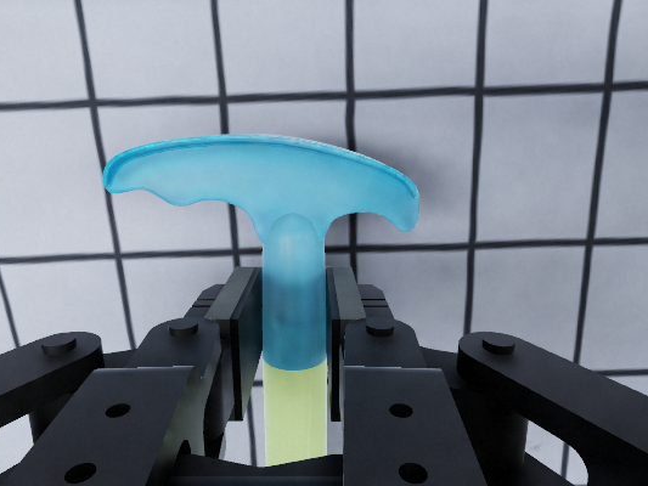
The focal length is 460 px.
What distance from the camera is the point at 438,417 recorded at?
0.155 feet

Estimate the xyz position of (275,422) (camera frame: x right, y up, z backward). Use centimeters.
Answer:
(-1.3, -4.8, -12.1)

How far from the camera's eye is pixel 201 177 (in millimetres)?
108

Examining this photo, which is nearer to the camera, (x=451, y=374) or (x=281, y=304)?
(x=451, y=374)

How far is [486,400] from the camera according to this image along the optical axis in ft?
0.227

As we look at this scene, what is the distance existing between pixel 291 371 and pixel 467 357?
5.6 centimetres

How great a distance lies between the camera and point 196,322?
0.078 m

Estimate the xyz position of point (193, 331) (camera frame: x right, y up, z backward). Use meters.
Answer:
(-0.022, -0.015, -0.077)

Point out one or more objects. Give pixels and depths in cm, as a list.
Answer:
- blue toy [272, 173]: 10.8 cm

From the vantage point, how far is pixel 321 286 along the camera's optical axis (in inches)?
4.53

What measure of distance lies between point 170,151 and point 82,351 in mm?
52

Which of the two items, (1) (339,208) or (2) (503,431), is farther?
(1) (339,208)

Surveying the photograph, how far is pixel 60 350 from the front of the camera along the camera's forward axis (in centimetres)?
7.0

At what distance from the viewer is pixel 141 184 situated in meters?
0.108

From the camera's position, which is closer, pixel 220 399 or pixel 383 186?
pixel 220 399

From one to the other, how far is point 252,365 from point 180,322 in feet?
0.098

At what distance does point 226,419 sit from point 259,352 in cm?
3.2

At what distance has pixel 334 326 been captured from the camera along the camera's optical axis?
8.6 cm
